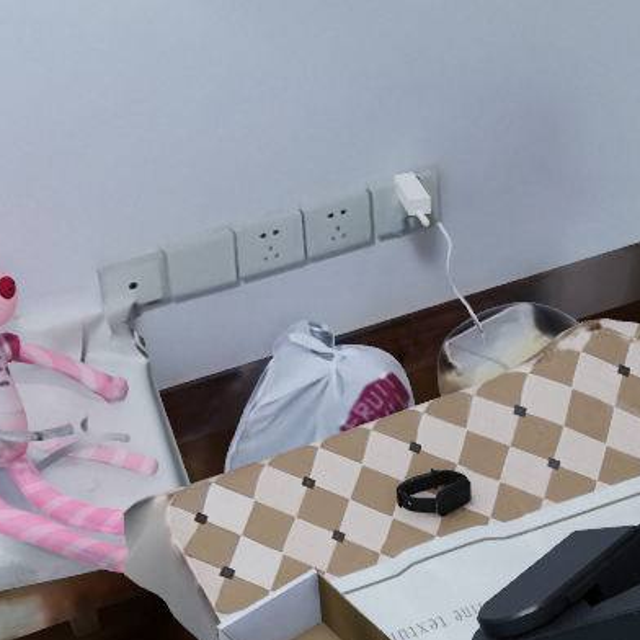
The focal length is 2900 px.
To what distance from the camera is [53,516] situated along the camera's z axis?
333.1 centimetres

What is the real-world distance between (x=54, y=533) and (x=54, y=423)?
0.697 ft

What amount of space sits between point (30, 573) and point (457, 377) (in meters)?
0.632

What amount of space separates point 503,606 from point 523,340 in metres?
1.179

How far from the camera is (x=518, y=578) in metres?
2.491

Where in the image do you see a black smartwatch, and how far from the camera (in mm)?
(457, 495), 2961 mm

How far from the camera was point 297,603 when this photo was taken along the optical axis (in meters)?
2.839

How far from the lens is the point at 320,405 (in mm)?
3492

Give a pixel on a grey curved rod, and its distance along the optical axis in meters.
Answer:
[66,430], 3.339 meters

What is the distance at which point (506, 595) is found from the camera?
2.463 meters

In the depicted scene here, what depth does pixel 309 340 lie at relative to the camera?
11.654ft

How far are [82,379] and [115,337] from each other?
11.6 cm

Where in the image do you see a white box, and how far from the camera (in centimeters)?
(301, 621), 285.7 centimeters

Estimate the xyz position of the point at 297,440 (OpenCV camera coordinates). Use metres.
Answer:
(-0.026, 0.144, 3.475)

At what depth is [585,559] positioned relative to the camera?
2.464 m

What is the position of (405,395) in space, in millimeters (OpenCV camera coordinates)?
(105, 93, 3565)

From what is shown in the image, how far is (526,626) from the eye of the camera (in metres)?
2.408
